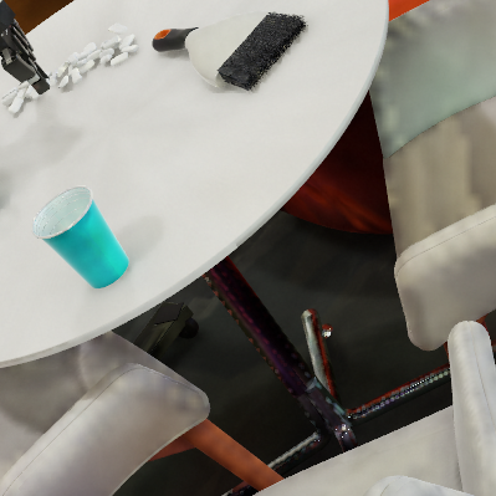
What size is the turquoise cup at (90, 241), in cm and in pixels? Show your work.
True size: about 13.8 cm
Edges: (49, 200), (122, 273)
Apparent size = sqrt((122 - 49)^2 + (273 - 200)^2) = 103 px
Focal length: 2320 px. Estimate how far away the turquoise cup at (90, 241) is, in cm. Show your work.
Distance = focal length * true size / apparent size = 2320 * 13.8 / 103 = 310.8 cm
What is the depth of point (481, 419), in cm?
270.1
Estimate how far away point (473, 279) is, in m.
3.05
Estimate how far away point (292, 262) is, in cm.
427.2
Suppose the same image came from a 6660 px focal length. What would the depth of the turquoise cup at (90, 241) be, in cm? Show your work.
Distance = focal length * true size / apparent size = 6660 * 13.8 / 103 = 892.3 cm
